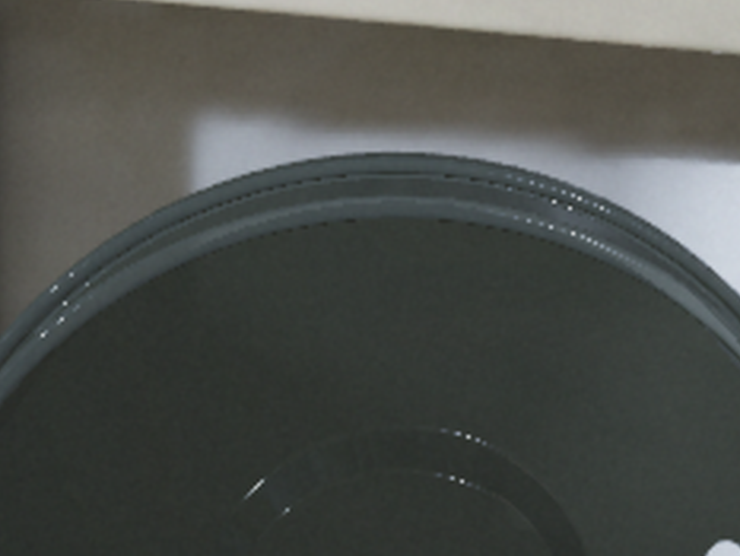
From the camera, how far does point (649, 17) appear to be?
19.5 cm

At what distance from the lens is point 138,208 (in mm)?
301

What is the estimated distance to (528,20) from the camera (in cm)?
19.7

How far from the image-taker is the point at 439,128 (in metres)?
0.287

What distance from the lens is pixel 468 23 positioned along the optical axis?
0.652ft

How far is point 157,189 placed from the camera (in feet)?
0.982

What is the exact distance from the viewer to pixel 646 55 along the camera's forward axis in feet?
0.905

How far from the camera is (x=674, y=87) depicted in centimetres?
27.7
